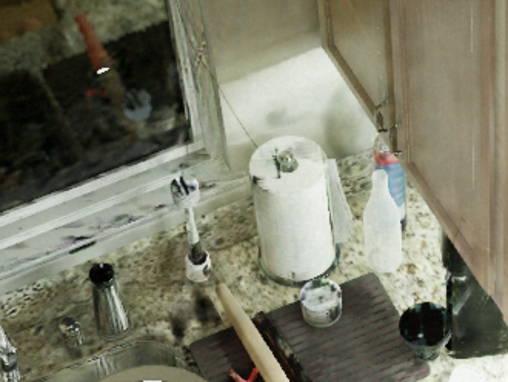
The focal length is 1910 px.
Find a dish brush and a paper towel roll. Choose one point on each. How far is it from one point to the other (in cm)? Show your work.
Dish brush: pixel (199, 265), depth ≈ 398.2 cm
Paper towel roll: pixel (314, 219), depth ≈ 388.0 cm
Gap in the image plane ≈ 26.8 cm
Depth gap = 398.2 − 388.0 = 10.2 cm
Total distance = √(gap in the image plane² + depth gap²) = √(26.8² + 10.2²) = 28.7 cm
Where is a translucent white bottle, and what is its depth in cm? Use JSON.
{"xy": [382, 219], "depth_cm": 390.7}
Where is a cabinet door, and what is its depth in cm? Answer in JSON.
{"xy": [451, 99], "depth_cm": 316.3}
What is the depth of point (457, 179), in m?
3.293
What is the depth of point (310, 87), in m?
3.895
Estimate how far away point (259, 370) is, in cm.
382.7
